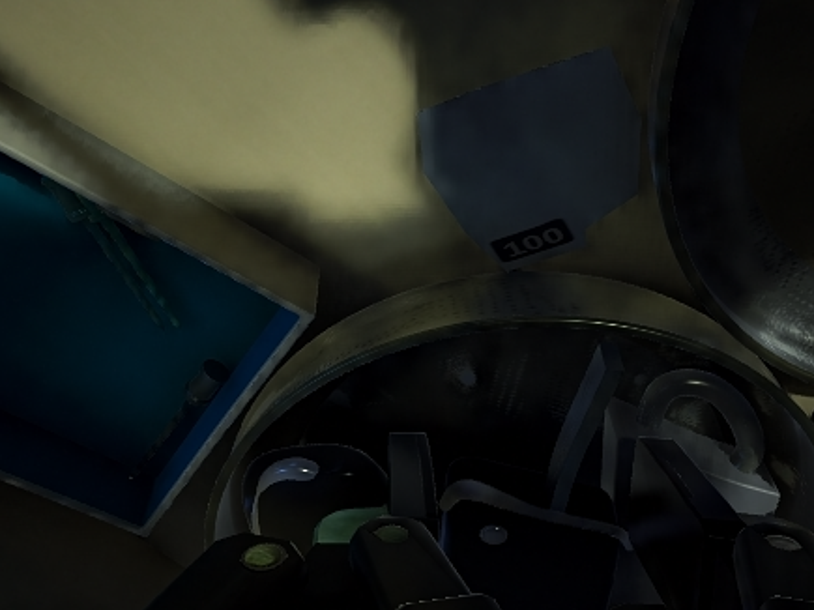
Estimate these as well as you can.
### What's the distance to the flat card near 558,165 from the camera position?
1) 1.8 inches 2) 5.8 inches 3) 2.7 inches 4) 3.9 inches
2) 5.8 inches

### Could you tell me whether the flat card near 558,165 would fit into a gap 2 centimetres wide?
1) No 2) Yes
1) No

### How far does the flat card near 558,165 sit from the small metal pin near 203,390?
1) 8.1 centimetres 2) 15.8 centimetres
1) 8.1 centimetres

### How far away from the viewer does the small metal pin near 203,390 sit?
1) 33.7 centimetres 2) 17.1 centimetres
2) 17.1 centimetres

